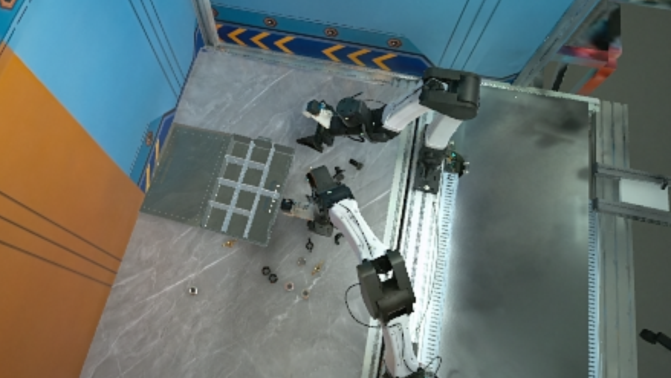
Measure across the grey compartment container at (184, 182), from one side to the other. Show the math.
Actual size: about 30.0 cm
Edge pixels: (203, 229), (229, 133)
Size in pixels = sqrt((229 - 203)^2 + (229 - 133)^2) = 99 px
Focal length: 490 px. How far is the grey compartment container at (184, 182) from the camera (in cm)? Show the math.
Depth = focal length * actual size / size in pixels = 490 * 30.0 / 99 = 148.5 cm
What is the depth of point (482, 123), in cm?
147.3
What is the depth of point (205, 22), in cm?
156.8
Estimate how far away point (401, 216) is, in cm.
139.6
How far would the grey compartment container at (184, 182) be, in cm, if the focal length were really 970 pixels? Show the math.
Depth = focal length * actual size / size in pixels = 970 * 30.0 / 99 = 293.9 cm
